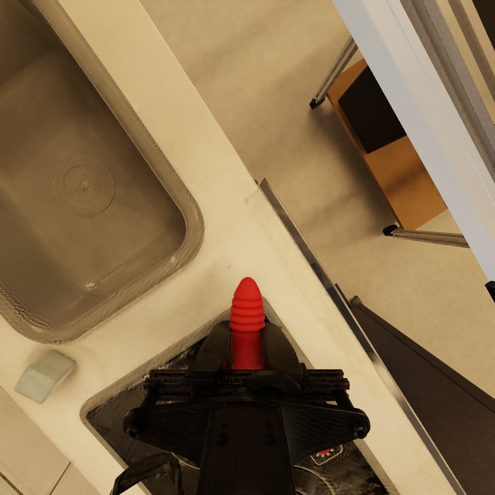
The light gray block at x=33, y=376 is located 16 cm from the end effector's fingertips.
